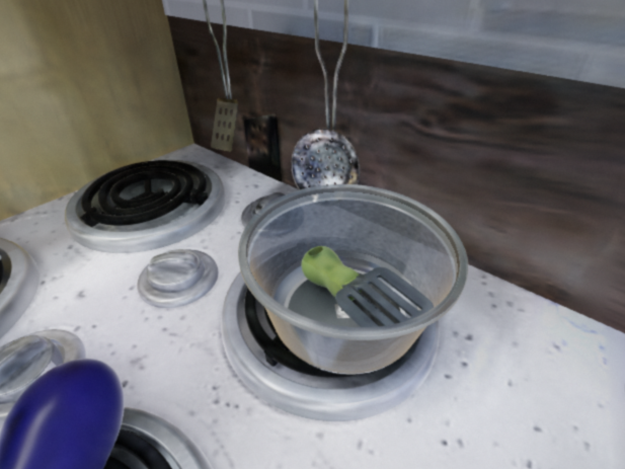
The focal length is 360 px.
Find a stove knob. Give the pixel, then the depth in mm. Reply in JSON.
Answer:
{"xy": [169, 265], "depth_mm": 240}

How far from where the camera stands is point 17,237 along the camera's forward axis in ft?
0.944

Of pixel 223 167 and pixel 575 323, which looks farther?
pixel 223 167

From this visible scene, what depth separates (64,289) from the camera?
245 mm

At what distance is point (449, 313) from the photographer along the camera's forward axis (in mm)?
231

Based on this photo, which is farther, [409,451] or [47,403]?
[409,451]

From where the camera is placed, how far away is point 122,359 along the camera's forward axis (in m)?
0.204

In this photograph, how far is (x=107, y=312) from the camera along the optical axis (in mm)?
229

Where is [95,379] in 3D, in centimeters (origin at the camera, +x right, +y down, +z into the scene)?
(-8.5, 5.6, 13.8)

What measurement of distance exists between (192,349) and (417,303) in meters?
0.132

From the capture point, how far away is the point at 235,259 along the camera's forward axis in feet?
0.883

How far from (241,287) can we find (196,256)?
0.043 meters

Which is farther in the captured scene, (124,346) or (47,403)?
(124,346)

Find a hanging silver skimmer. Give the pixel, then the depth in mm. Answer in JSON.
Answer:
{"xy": [305, 179], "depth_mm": 238}

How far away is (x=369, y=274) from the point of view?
7.05 inches

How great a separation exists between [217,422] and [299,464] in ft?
0.148

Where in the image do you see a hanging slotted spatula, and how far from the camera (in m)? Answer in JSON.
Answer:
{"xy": [225, 131], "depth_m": 0.274}

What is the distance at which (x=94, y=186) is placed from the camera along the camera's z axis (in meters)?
0.316

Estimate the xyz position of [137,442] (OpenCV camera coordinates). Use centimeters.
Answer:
(-7.5, 8.9, 15.2)

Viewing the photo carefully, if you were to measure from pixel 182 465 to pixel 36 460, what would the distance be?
55 millimetres
